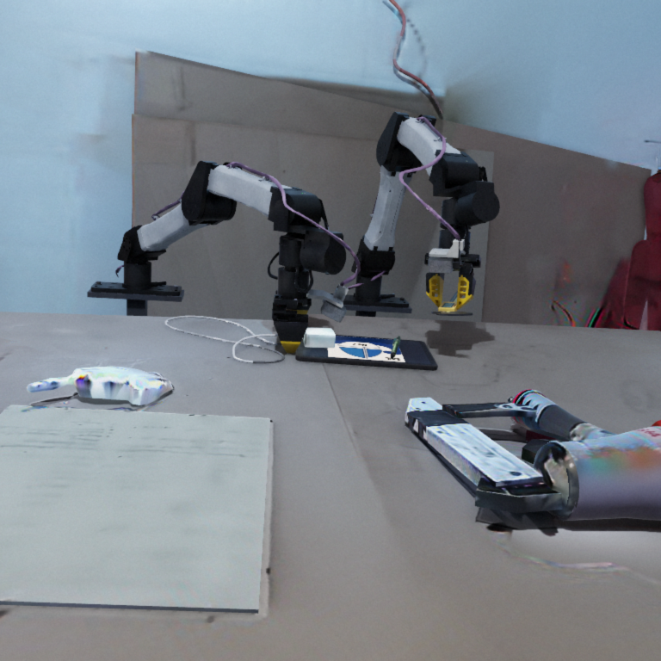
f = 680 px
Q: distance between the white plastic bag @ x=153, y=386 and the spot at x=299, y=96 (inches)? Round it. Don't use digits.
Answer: Fifty-eight inches.
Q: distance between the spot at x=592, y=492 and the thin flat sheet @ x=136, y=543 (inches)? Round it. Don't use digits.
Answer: Seventeen inches.
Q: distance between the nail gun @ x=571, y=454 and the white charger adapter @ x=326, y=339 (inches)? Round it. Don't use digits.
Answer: Twenty-four inches.
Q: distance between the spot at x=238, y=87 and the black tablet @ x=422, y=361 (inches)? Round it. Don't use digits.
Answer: Fifty-one inches.
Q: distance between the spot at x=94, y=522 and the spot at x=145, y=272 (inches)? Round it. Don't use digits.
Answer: Thirty-nine inches.
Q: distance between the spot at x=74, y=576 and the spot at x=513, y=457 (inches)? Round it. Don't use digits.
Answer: Eighteen inches.
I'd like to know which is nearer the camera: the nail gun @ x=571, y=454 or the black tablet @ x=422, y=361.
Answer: The nail gun.
